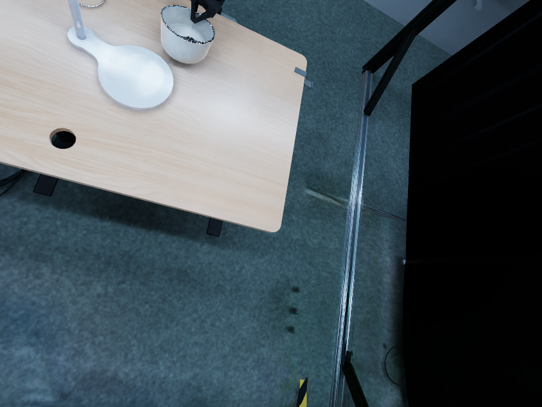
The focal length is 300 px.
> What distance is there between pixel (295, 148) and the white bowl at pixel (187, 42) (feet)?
3.2 feet
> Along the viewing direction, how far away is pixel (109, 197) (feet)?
4.0 feet
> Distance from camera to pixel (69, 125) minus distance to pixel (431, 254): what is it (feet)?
-3.1 feet
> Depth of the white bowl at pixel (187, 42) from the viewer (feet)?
2.3 feet
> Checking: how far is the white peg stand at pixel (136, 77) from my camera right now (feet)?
2.4 feet
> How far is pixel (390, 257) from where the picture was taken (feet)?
5.6 feet
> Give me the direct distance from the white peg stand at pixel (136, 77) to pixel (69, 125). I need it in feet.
0.6 feet
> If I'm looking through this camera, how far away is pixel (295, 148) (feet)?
5.4 feet
